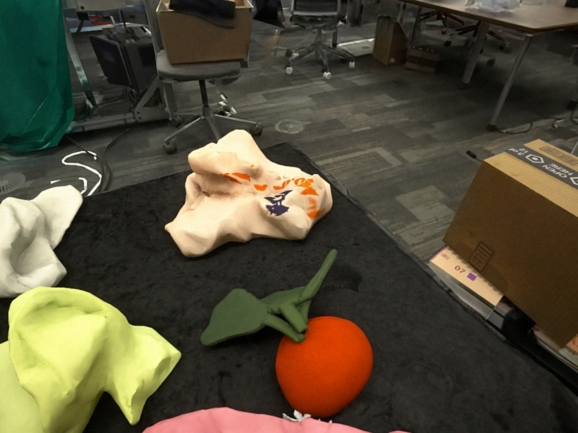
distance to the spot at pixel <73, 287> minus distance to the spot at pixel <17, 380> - 5.3 inches
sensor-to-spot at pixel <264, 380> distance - 12.4 inches
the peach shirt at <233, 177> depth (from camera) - 16.4 inches
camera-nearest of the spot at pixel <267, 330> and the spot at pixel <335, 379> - the spot at pixel <335, 379>
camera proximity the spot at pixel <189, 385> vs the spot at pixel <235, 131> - the spot at pixel <189, 385>
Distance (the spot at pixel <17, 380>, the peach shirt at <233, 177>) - 10.6 inches
